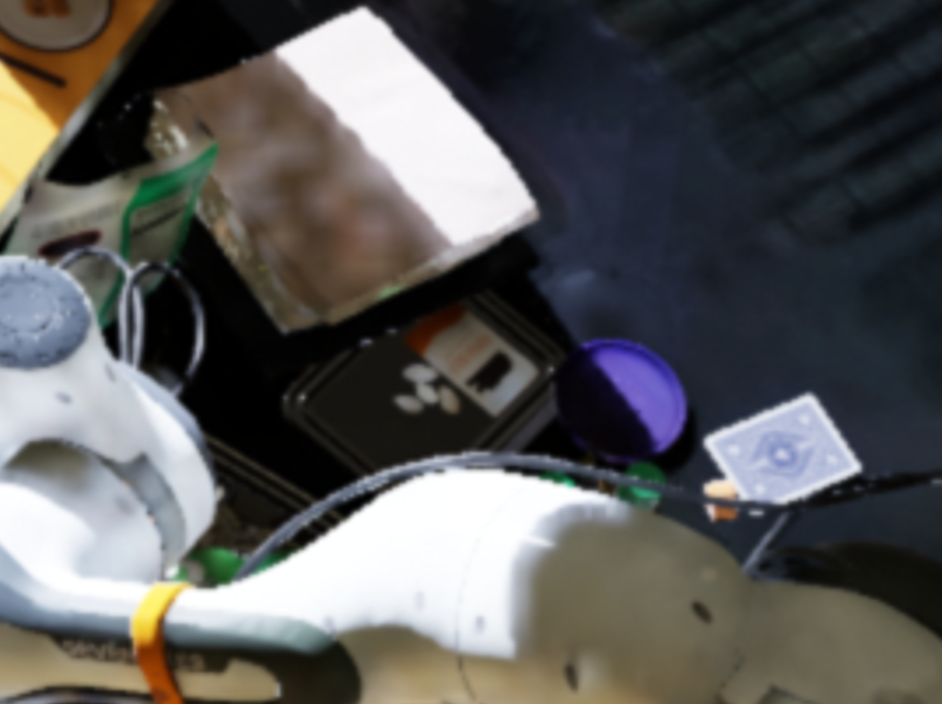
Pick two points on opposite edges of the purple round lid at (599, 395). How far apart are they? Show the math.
True size ≈ 8.8 cm
Endpoints: (553, 380), (682, 423)
Size in the image = √((682 − 553)² + (423 − 380)²) = 136 px
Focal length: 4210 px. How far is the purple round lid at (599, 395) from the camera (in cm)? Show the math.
Depth = focal length × true size / size in the image = 4210 × 8.8 / 136 = 272.4 cm
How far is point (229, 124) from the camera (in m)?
2.699
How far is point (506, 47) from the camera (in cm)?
286.8
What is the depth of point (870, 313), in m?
2.803
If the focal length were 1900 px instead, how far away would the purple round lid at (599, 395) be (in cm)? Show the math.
Depth = focal length × true size / size in the image = 1900 × 8.8 / 136 = 122.9 cm
